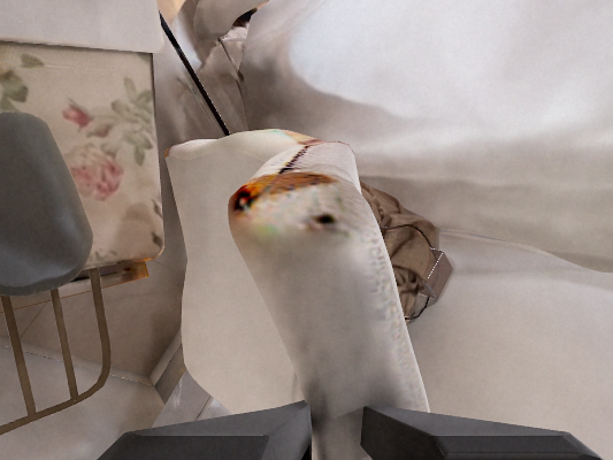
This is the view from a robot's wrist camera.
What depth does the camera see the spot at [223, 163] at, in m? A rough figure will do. 0.20 metres.
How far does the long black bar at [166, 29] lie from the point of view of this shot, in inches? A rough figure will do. 43 inches.
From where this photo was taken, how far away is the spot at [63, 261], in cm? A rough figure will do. 24 centimetres.
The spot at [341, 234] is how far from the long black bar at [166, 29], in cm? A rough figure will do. 127 centimetres.
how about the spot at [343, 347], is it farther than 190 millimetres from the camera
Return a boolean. False
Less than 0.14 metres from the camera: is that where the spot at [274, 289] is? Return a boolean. True
